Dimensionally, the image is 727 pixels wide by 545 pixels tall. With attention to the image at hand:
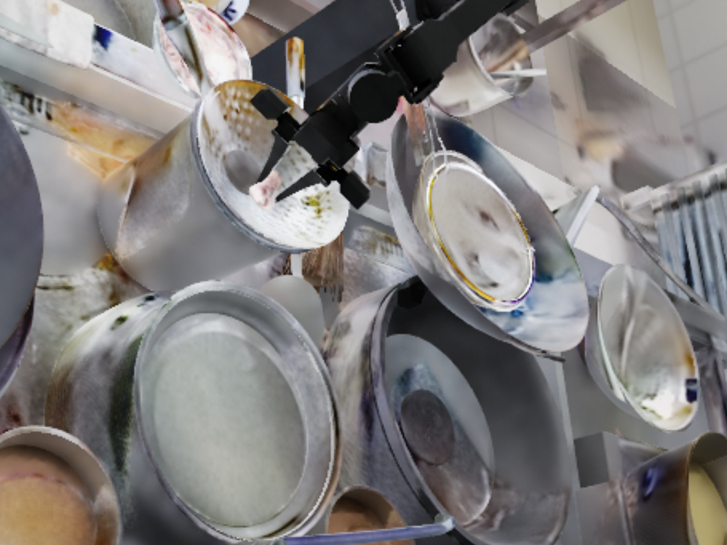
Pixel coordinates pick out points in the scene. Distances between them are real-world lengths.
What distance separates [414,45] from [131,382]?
0.514 meters

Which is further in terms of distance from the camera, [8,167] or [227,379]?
[227,379]

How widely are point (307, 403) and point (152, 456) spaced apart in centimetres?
28.6

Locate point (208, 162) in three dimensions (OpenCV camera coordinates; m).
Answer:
(-0.187, -0.133, 1.340)

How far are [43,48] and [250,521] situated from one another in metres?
0.639

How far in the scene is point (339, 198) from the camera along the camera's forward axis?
1443 millimetres

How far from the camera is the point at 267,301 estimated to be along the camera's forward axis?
1.380 m

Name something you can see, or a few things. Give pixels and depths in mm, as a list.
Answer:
- white cloth [35,8]: 1395 mm
- metal pan [657,344]: 2376 mm
- mesh strainer [491,254]: 1813 mm

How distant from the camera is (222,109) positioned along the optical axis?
4.543ft

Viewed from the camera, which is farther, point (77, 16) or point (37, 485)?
point (77, 16)

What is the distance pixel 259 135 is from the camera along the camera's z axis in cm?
143.7

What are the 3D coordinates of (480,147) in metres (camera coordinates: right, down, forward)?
(0.195, -0.209, 1.869)

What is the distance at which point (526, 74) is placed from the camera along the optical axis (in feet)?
9.470

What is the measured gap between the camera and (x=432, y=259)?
5.024ft

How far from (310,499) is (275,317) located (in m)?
0.228

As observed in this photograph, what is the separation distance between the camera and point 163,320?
1.280 m

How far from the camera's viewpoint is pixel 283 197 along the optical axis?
1.381 m
